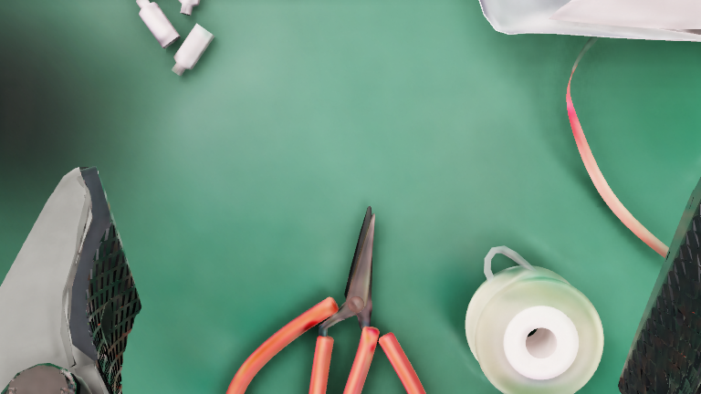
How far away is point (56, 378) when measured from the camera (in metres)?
0.085

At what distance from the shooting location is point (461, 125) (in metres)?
0.313

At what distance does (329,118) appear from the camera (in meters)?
0.314

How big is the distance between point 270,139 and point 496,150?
9.0cm

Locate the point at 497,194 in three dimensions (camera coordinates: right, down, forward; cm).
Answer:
(5.8, -0.1, 31.4)

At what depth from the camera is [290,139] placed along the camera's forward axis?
315mm

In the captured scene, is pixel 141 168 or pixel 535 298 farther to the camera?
pixel 141 168

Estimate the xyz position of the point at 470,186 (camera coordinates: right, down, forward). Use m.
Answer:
(0.048, -0.004, 0.314)

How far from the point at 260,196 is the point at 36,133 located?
0.307ft

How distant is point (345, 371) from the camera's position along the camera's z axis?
1.051 ft

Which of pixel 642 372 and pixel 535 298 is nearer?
pixel 642 372

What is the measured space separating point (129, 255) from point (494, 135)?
154 millimetres

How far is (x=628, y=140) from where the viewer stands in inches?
12.26

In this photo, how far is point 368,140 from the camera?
314mm

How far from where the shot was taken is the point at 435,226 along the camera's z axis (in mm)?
315

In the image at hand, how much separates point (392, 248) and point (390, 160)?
0.035m

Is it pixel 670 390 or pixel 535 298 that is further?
pixel 535 298
